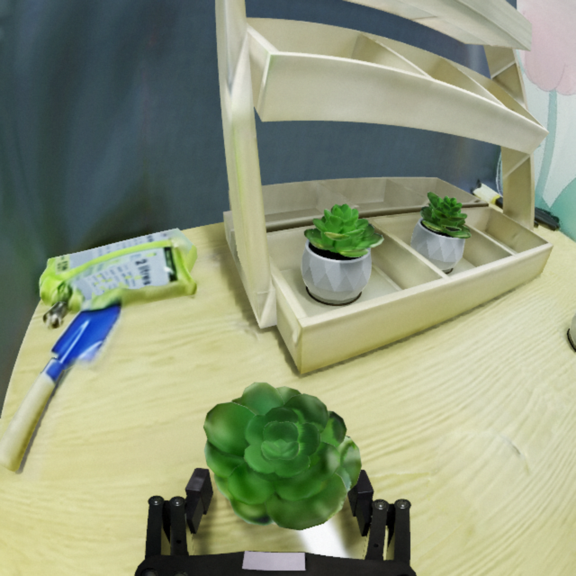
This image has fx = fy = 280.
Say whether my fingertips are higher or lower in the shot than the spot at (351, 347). lower
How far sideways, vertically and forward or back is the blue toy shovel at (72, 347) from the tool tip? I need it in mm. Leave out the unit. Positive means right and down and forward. [-194, -36, +91]
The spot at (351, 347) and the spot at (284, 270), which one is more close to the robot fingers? spot at (351, 347)
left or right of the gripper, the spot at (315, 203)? right
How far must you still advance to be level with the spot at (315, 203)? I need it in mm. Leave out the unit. 319
